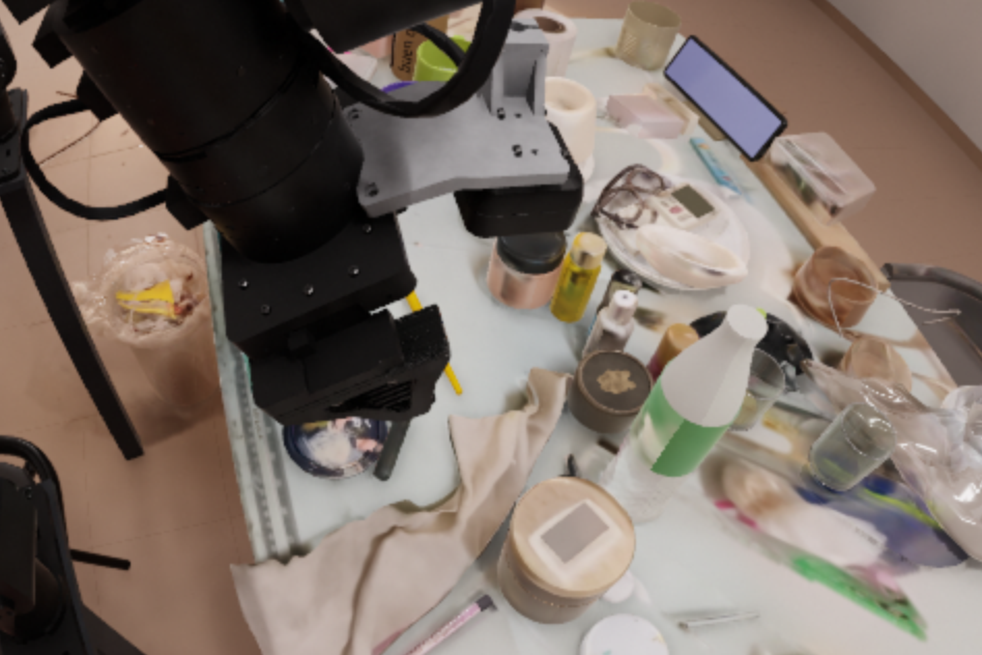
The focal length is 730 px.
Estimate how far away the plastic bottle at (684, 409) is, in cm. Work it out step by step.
Actual size ≈ 5.7 cm
Edge pixels: (654, 386), (720, 437)
Apparent size = sqrt((720 - 654)^2 + (437 - 386)^2) = 83 px
Distance from the camera = focal length * actual size / apparent size = 730 * 5.7 / 83 = 50.1 cm
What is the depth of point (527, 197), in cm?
23.7
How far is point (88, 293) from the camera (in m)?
1.162
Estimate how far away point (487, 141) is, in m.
0.230
